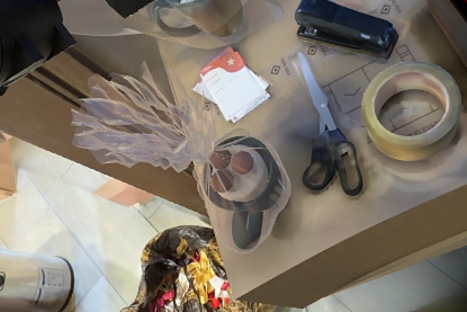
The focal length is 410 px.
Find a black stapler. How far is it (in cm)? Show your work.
Pixel: (334, 26)
Edges: (294, 14), (398, 39)
Apparent span = √((398 - 294)² + (39 - 14)²) = 107 px
True span ≈ 13.3 cm
Depth = focal length × true span / apparent span = 410 × 13.3 / 107 = 51.0 cm
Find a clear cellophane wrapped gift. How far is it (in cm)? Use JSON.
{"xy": [160, 132], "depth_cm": 35.8}
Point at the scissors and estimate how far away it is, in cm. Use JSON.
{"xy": [325, 146], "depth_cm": 50.4}
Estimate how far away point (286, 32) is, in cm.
58.3
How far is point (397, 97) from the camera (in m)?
0.50
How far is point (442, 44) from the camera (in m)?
0.50
